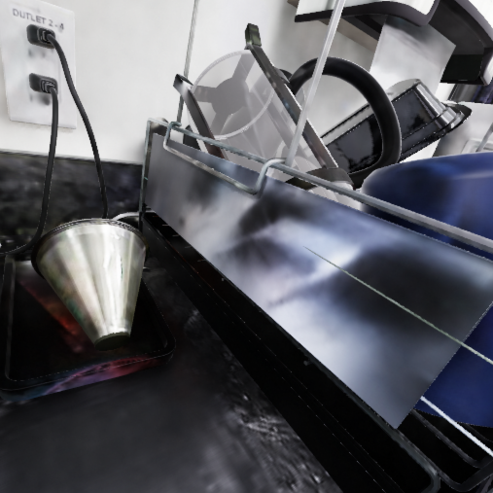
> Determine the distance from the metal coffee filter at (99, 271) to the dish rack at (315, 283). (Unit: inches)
6.3 inches
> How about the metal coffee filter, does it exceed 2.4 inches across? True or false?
true
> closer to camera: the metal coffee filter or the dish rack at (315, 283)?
the dish rack
